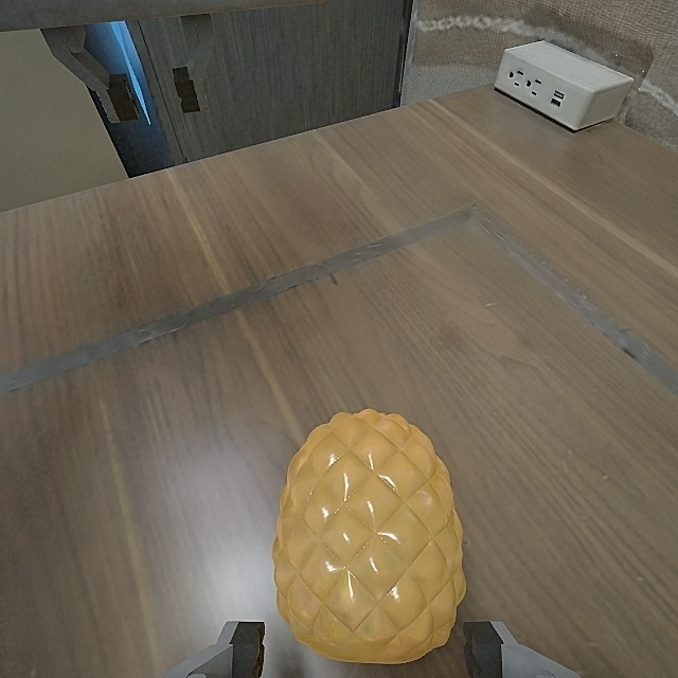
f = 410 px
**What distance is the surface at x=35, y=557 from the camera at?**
22.0 centimeters.

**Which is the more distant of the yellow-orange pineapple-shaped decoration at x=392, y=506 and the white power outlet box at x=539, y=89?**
I'd go with the white power outlet box.

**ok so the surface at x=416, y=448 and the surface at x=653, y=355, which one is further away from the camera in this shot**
The surface at x=653, y=355 is the more distant one.

